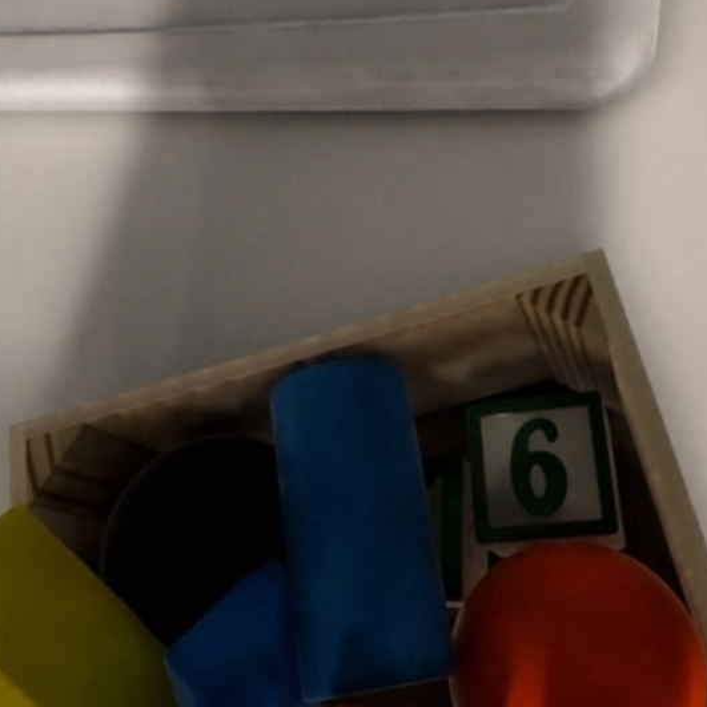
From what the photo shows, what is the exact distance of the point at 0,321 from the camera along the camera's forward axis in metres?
0.285

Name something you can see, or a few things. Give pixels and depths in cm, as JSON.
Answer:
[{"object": "block", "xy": [541, 494], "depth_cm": 18.0}, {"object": "long blue cylinder", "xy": [370, 518], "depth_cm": 16.0}]

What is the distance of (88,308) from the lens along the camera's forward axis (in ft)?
0.904

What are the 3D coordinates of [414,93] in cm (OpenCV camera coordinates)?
(1.8, -7.7, 25.1)

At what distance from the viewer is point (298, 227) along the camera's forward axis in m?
0.260

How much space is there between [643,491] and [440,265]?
0.082 metres

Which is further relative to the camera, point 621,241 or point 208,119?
point 208,119

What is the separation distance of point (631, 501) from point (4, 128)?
0.250 metres

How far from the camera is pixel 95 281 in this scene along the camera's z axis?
0.278m

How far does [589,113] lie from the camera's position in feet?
0.790

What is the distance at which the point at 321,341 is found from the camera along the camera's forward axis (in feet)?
0.575

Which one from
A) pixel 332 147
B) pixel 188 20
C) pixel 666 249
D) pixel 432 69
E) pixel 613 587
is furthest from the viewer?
pixel 188 20

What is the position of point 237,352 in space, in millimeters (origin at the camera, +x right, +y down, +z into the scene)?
(-33, -1, 253)

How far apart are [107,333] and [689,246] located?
17.2 centimetres

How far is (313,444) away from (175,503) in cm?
3.5

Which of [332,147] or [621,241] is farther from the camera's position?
[332,147]

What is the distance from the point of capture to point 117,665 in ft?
0.560

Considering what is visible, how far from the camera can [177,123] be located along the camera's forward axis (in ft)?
0.946
